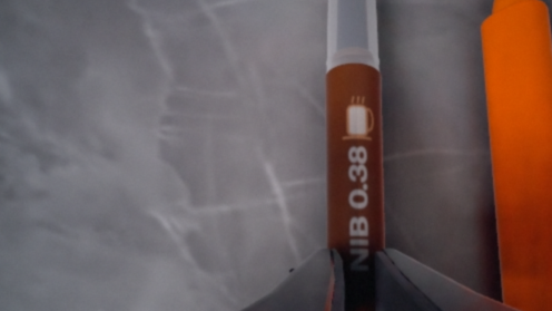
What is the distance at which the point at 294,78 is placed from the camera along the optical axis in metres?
0.105

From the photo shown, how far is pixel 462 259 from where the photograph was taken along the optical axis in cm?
8.8

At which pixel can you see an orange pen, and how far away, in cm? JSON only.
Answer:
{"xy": [528, 252], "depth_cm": 7.5}

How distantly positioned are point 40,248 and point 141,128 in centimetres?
3.6

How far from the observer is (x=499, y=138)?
86mm

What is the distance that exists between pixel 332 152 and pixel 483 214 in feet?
0.141

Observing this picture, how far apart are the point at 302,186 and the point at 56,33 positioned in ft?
0.255

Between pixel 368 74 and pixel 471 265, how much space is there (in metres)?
0.050

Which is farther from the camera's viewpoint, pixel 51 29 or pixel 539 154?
pixel 51 29

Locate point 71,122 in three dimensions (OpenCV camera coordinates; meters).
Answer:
(-0.051, -0.008, 0.110)

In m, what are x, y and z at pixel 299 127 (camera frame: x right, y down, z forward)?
(0.006, -0.007, 0.102)

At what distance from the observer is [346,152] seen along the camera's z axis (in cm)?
7.5

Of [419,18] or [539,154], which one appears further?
[419,18]

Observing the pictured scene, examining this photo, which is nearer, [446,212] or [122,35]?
[446,212]

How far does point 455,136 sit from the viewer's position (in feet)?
0.314

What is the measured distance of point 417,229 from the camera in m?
0.092

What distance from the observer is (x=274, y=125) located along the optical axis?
10.3 cm

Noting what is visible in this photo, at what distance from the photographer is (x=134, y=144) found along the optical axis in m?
0.106
